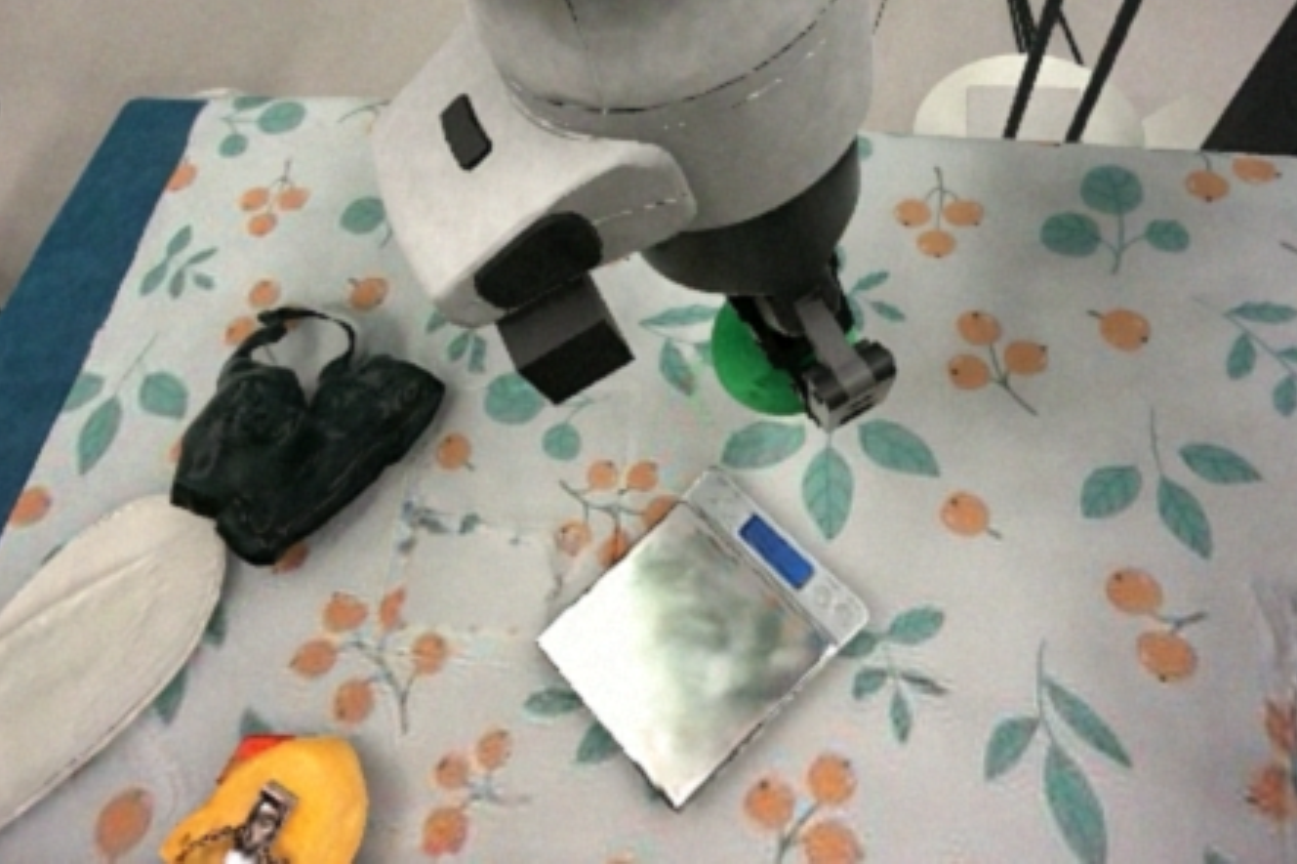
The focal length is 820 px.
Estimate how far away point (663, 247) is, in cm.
22.7
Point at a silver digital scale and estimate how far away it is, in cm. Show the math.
Position in the image: (707, 590)
Edge pixels: (606, 728), (795, 539)
Apparent size = √((795 - 606)² + (728 - 539)²) = 267 px
True size ≈ 12.2 cm
Distance from the camera = focal length · true size / apparent size = 820 · 12.2 / 267 = 37.5 cm
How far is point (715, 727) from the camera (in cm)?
36.1
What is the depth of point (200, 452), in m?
0.423
